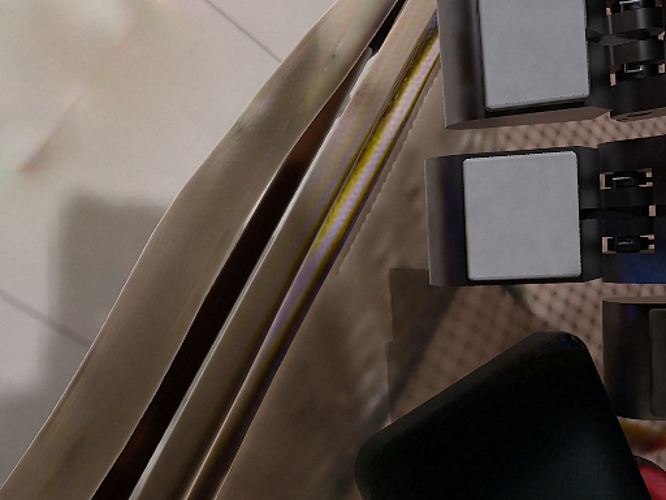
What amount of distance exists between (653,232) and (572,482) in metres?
0.06

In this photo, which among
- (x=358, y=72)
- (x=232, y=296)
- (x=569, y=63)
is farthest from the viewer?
(x=358, y=72)

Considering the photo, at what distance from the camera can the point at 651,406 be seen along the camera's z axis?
0.15 metres

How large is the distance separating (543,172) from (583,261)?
0.02 meters

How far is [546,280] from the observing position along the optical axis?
0.13m

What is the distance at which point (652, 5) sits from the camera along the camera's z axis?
126 millimetres

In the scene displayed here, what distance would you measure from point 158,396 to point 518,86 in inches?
11.99

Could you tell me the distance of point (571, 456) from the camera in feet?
0.46

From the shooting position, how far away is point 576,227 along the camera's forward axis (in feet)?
0.41

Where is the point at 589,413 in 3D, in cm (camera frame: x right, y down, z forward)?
(6.1, 3.9, 14.5)

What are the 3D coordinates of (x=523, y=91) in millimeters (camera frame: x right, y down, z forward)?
(38, -32, 122)

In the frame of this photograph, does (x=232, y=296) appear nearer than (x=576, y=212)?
No

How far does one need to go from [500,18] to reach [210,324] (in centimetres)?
30.0

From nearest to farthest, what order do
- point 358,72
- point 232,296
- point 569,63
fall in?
point 569,63, point 232,296, point 358,72

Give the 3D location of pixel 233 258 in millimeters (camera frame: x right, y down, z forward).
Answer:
(-66, 6, 403)

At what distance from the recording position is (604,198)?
13.3 centimetres

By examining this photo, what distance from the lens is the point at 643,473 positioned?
280mm

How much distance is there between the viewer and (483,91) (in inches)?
4.94

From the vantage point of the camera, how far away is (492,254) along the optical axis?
128 millimetres

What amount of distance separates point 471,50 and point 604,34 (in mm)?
28

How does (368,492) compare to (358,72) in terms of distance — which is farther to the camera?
(358,72)

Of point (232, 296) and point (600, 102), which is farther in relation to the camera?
point (232, 296)
